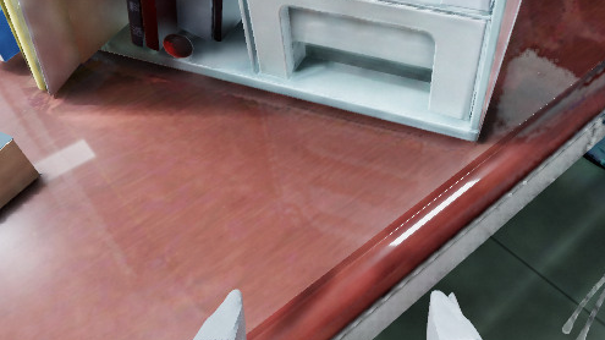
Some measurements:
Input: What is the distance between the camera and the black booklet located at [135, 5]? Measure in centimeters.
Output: around 28.6 centimeters
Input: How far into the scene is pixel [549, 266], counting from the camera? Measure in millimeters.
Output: around 1049 millimeters
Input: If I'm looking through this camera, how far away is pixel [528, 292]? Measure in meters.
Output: around 1.015 meters
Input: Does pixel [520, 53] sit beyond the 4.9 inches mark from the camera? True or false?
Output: true
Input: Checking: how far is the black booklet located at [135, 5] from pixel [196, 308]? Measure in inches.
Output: around 6.7 inches
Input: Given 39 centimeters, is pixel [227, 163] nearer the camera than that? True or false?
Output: true
